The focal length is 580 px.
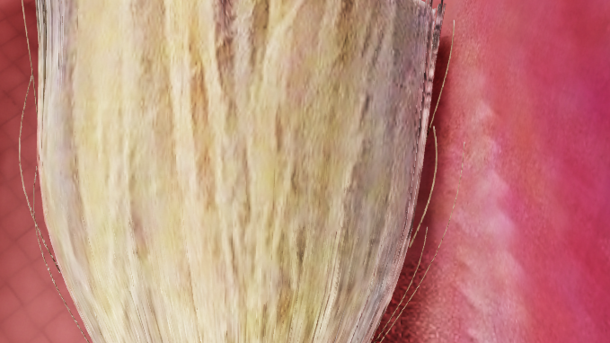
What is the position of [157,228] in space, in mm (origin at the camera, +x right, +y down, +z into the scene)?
(-41, 16, 158)

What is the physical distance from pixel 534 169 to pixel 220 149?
0.094 m

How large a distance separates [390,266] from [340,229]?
0.059ft

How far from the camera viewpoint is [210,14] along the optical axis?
192mm

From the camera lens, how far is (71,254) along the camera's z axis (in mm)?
151

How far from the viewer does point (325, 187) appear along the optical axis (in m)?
0.180

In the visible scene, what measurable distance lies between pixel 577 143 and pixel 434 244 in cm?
7.5

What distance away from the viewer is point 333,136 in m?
0.187

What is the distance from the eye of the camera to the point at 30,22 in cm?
23.2

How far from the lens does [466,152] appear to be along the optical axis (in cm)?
23.5

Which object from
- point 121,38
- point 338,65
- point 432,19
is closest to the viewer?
point 121,38

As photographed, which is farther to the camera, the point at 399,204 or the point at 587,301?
the point at 399,204

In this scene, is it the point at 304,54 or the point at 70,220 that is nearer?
the point at 70,220

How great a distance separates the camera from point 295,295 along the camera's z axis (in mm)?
162

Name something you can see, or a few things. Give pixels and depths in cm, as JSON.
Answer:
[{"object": "broom", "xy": [258, 167], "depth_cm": 17.3}]

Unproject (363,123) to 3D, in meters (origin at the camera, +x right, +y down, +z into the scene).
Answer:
(0.018, -0.016, 0.194)

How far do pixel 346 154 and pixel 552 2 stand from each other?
75 mm

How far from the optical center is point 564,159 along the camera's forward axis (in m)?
0.174
